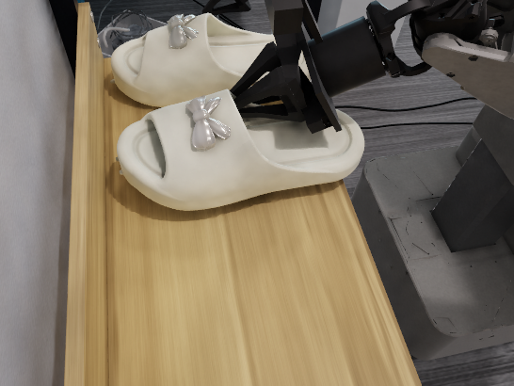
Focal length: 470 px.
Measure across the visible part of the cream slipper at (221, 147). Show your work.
Actual span ≈ 23.6 cm
Endpoints: (119, 170), (353, 119)
Span in the image = sqrt((353 - 119)^2 + (170 - 119)^2) = 239 px
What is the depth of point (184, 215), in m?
0.46
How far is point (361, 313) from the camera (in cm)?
40.5
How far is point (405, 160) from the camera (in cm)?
130.4
